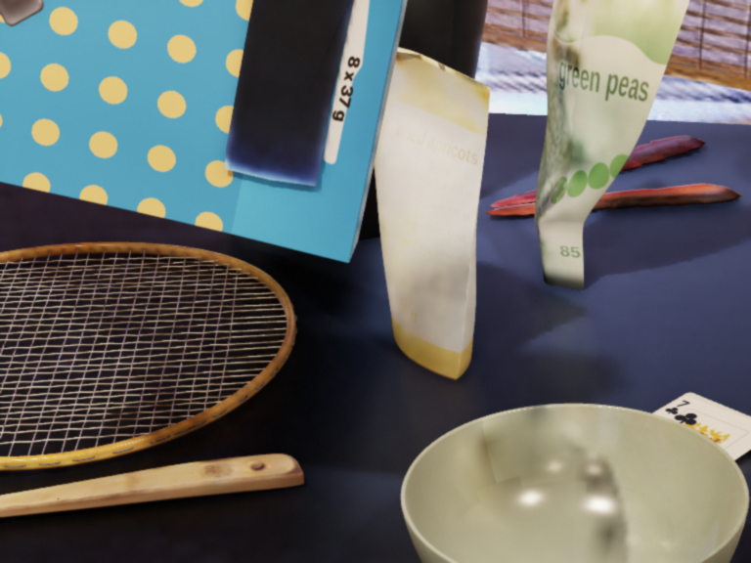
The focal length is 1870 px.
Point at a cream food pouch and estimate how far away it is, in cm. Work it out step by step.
Location: (429, 109)
Edges: (416, 363), (436, 61)
Apparent size = sqrt((436 - 416)^2 + (363 - 61)^2) = 303 px
Actual size ≈ 18.8 cm
Depth = focal length * actual size / apparent size = 1870 * 18.8 / 303 = 116.0 cm
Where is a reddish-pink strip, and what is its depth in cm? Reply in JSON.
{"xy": [661, 148], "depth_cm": 140.8}
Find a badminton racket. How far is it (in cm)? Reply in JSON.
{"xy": [258, 380], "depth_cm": 111.3}
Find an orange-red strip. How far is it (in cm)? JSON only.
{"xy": [648, 200], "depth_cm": 132.7}
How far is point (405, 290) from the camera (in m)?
1.126
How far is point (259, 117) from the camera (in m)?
0.879
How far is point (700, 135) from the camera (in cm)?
144.9
